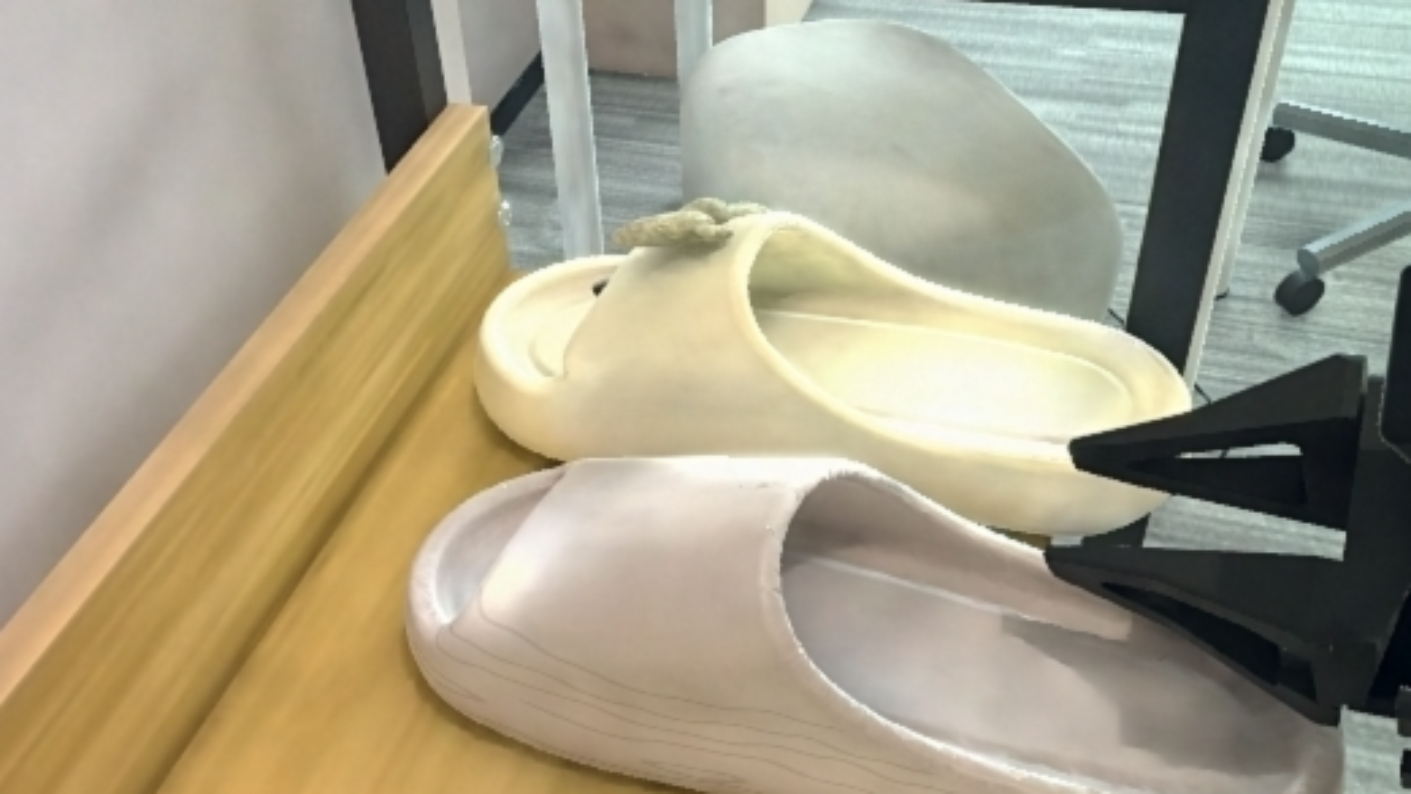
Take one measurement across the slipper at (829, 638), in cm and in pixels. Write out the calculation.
Real span ≈ 26.7 cm
Edges: (422, 545), (1345, 757)
Apparent span = √((1345 − 422)² + (757 − 545)²) = 947 px
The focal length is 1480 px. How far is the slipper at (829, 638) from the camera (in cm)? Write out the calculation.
Depth = focal length × real span ÷ apparent span = 1480 × 26.7 ÷ 947 = 41.7 cm
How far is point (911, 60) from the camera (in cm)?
163.3
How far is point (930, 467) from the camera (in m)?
0.483
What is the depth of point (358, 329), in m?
0.521
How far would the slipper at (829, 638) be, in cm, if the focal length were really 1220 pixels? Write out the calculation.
Depth = focal length × real span ÷ apparent span = 1220 × 26.7 ÷ 947 = 34.4 cm
